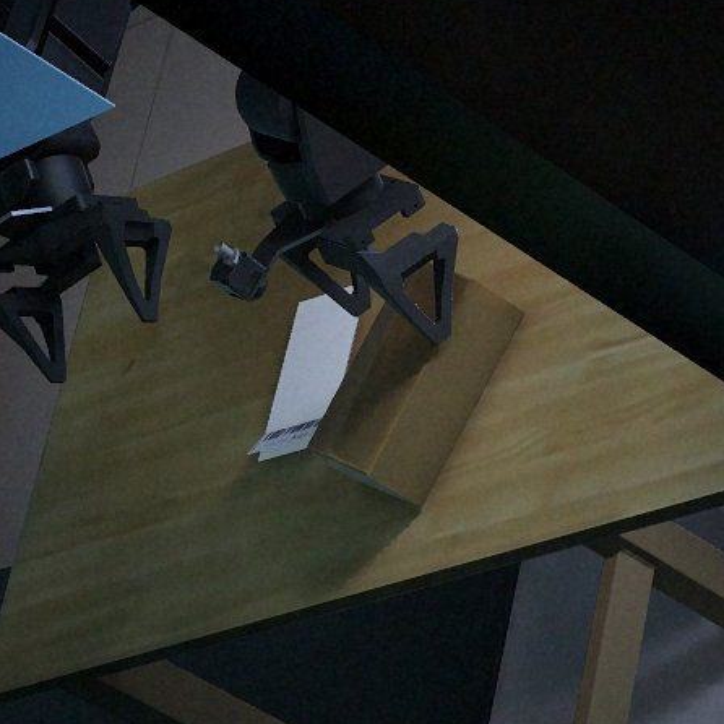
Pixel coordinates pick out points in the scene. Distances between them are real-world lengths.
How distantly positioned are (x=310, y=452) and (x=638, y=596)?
2.536 ft

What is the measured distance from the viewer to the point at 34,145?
9.126 ft

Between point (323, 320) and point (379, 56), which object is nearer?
point (379, 56)

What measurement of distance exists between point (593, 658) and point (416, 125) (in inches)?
63.80

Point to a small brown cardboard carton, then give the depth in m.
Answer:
(392, 401), 2.523 m

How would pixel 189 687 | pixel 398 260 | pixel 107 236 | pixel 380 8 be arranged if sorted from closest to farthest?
pixel 380 8, pixel 398 260, pixel 107 236, pixel 189 687

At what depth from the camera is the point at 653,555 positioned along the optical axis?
10.795ft

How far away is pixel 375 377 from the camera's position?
99.98 inches

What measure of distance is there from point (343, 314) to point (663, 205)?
99.3cm

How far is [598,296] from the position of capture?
1.723m

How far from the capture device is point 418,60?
1.668m

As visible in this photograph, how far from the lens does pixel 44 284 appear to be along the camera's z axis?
110.96 inches

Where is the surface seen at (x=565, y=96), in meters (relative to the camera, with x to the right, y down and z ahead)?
(0.089, -0.116, 1.670)

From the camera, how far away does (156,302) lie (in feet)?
8.975

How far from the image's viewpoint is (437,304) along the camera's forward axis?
250.4 centimetres

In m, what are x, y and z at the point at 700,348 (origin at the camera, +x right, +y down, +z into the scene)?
(0.157, -0.006, 1.761)

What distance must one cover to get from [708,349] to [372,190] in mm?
751

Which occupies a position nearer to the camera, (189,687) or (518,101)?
(518,101)
